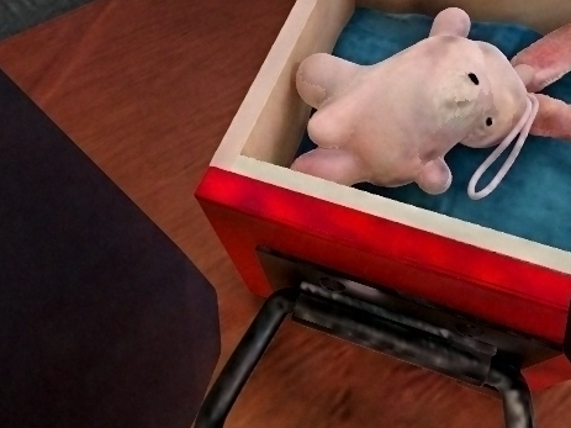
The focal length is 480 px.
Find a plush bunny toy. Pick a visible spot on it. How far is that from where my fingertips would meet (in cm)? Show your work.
Where the fingertips would meet: pixel (393, 318), depth ≈ 7.8 cm
Plush bunny toy: pixel (353, 119), depth ≈ 13.5 cm
Ahead = object depth − fingertip depth = 13.5 − 7.8 = 5.7 cm
Right of the fingertips ≈ -0.4 cm
Down from the fingertips ≈ -4.3 cm
Distance = √(ahead² + right² + down²) = √(5.7² + (-0.4)² + (-4.3)²) = 7.2 cm
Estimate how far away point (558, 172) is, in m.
0.158
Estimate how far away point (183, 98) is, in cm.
23.6
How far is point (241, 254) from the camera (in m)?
0.148
